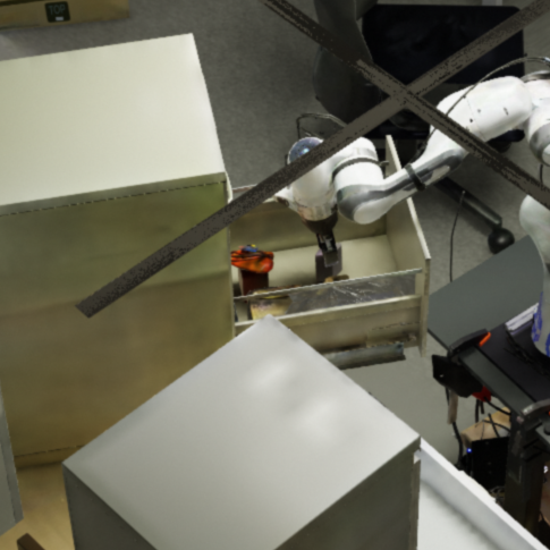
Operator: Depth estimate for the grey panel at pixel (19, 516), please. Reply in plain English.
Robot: Somewhere near 3.94 meters.
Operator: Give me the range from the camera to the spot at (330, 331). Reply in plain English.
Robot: Close to 4.52 meters.
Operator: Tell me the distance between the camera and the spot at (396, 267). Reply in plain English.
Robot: Around 4.75 meters.
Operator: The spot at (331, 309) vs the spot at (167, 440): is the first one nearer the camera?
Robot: No.
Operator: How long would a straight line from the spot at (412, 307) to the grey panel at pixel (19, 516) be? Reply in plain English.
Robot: About 0.99 meters, straight-line.
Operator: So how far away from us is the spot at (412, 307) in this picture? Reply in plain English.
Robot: I'd estimate 4.52 meters.
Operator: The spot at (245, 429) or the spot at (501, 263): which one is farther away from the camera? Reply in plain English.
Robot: The spot at (501, 263).
